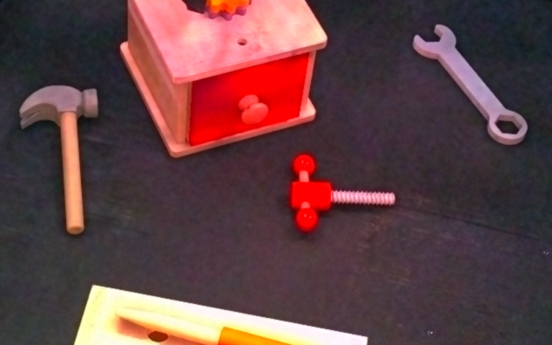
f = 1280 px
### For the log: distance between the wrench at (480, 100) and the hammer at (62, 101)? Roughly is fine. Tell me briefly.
Around 41 cm.

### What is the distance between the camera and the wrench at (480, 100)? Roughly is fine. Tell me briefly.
About 126 cm.

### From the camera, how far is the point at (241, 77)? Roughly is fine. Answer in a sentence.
The camera is 114 cm from the point at (241, 77).

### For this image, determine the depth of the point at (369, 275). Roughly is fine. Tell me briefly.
Estimated at 112 cm.

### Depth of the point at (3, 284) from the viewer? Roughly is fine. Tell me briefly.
About 108 cm from the camera.

